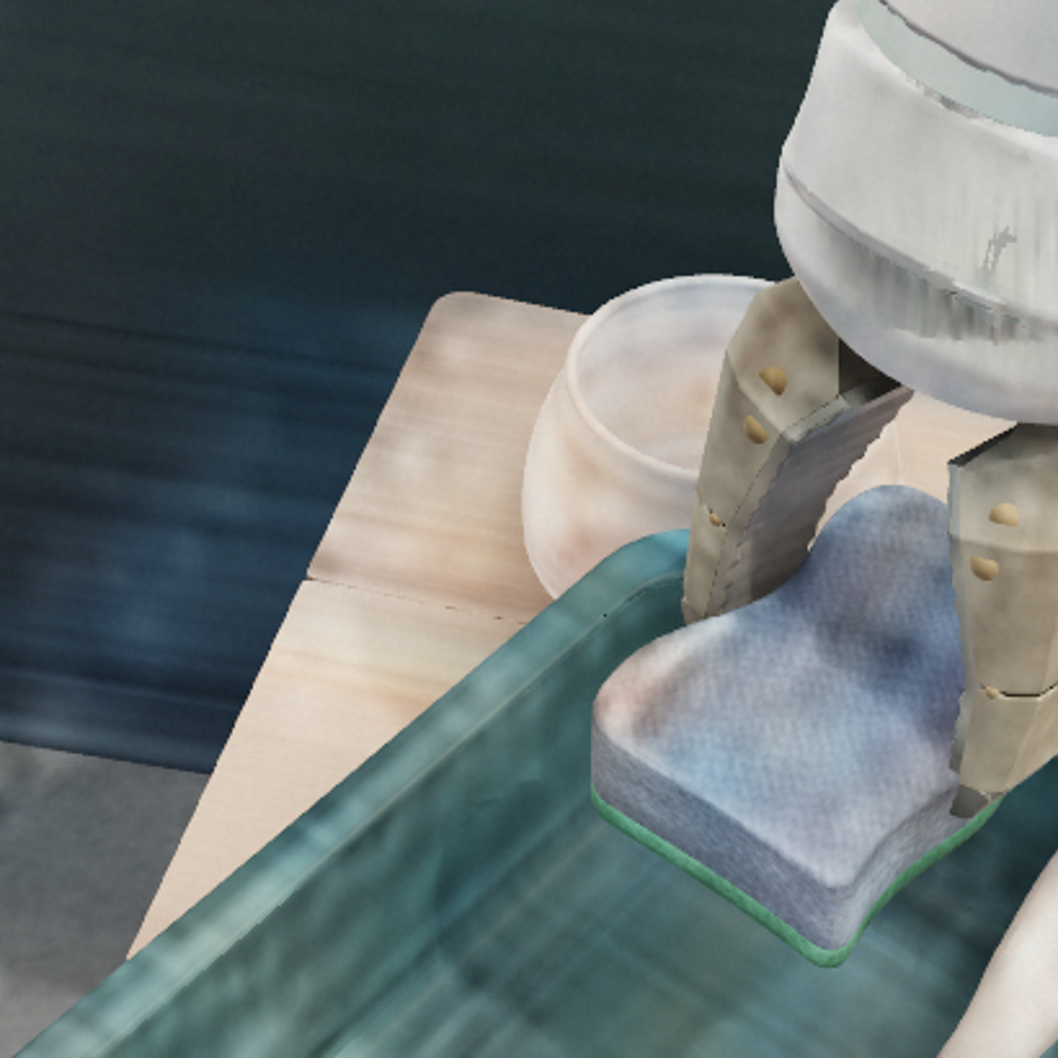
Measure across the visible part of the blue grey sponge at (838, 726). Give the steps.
True size: about 7.3 cm
Endpoints: (727, 613), (957, 847)
Size in pixels = sqrt((957 - 727)^2 + (847 - 613)^2) = 328 px
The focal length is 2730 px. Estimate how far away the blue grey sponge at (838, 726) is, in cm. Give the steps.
Depth = focal length * true size / size in pixels = 2730 * 7.3 / 328 = 60.8 cm
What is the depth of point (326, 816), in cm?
65.9
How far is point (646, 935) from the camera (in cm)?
71.6
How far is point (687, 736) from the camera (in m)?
0.592
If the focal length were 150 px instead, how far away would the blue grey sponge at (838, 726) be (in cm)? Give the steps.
Depth = focal length * true size / size in pixels = 150 * 7.3 / 328 = 3.3 cm
